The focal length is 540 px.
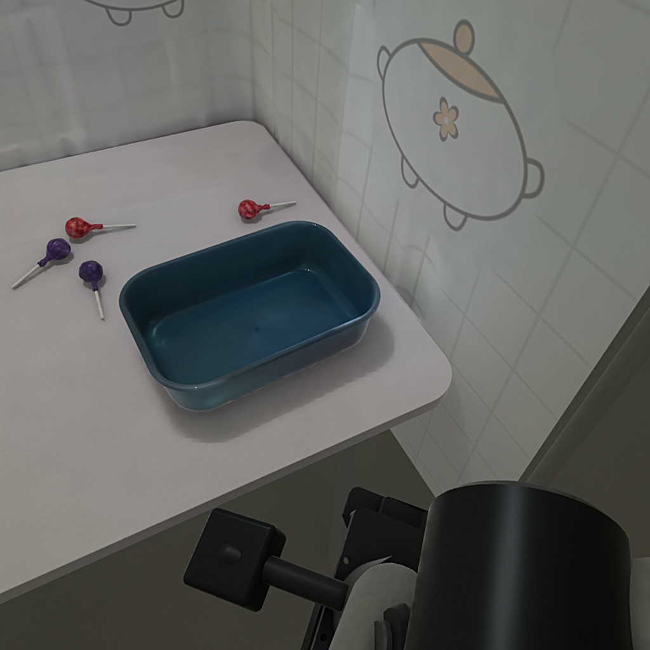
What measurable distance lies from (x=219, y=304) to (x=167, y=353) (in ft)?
0.28

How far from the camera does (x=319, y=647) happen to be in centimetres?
28.4

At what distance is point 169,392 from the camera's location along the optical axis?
50.6 centimetres

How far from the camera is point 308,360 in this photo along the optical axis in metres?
0.55

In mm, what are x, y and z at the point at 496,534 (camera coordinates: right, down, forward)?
(49, 60, 157)

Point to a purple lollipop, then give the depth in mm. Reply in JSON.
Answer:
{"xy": [64, 250], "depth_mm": 652}

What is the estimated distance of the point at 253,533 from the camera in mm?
289

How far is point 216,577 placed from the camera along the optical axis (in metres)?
0.28

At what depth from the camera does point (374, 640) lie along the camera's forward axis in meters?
0.20

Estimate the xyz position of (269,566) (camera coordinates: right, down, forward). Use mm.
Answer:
(-29, 125, 281)

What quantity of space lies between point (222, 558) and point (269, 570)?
26 millimetres

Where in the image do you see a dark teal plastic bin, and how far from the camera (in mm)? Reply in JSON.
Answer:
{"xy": [236, 349], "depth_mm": 580}

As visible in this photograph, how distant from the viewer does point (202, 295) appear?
0.62 metres

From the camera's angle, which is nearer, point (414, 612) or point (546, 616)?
point (546, 616)

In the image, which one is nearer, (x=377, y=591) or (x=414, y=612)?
(x=414, y=612)

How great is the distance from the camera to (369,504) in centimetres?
35.0

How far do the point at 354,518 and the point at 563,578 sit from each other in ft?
0.60

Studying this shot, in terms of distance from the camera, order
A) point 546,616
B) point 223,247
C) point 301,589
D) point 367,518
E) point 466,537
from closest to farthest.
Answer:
point 546,616, point 466,537, point 301,589, point 367,518, point 223,247

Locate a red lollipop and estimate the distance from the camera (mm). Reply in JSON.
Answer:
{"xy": [252, 211], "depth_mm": 712}

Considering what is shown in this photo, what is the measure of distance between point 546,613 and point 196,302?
53.1 centimetres
